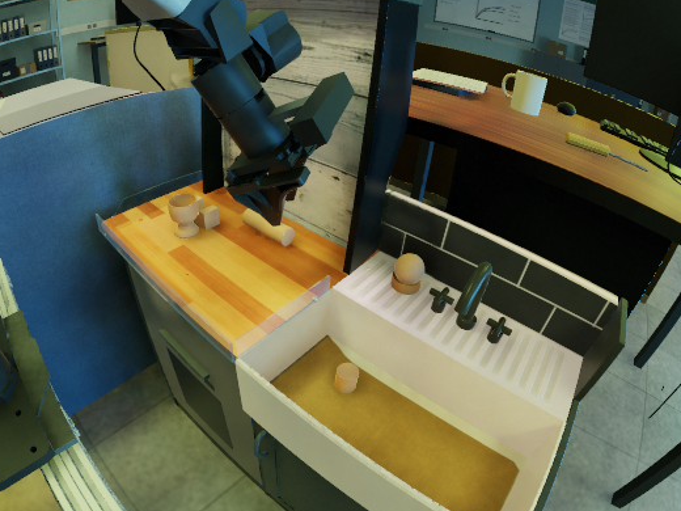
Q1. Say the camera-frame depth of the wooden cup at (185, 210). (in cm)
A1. Roughly 52.4 centimeters.

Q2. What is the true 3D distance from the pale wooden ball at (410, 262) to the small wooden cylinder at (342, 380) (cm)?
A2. 17.2 centimeters or so.

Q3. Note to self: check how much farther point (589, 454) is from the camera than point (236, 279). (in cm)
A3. Roughly 32.9 centimeters farther from the camera.

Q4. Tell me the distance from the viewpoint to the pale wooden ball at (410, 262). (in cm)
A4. It's 48.2 centimeters away.

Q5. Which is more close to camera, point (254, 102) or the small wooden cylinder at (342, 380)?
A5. point (254, 102)

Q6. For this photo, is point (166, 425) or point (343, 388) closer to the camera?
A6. It looks like point (343, 388) is nearer.

